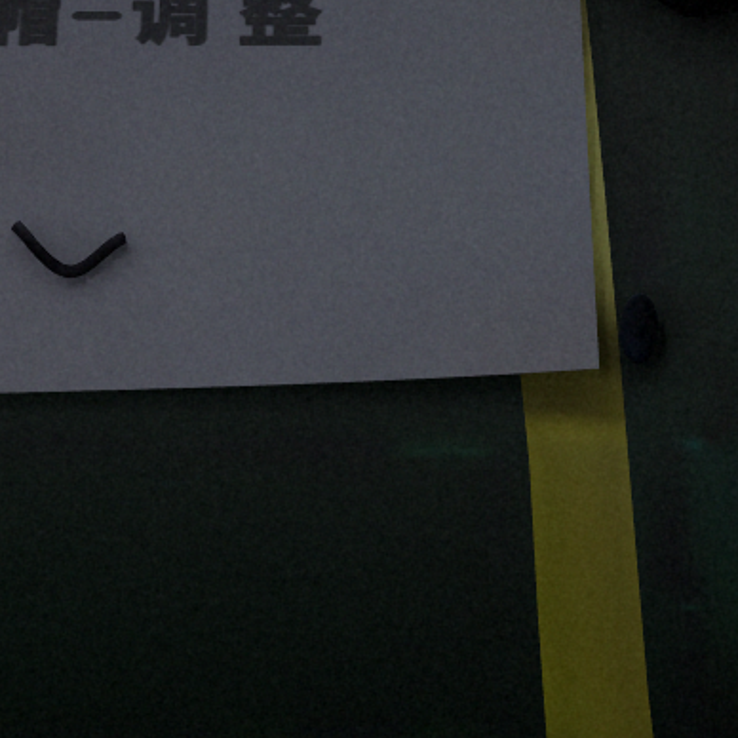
Seen from the camera, the point at <172, 52> lies at a depth of 39.6 in.
From the point at <430, 552> to the point at <499, 503> it is 0.7 in.
The small black bent rod seen at <48, 263> has a depth from the camera of 37.5 in.
Measured from the camera, the point at <67, 489> is 35.9 in away.
Looking through the camera, the point at <520, 653> is about 34.7 in away.
The point at <172, 52> and the small black bent rod seen at <48, 263> sit about 2.9 in from each other.
The point at <166, 476> lies at roughly 36.0 in from the camera.
The point at <269, 38> and the point at <520, 653> sit about 7.3 in from each other.
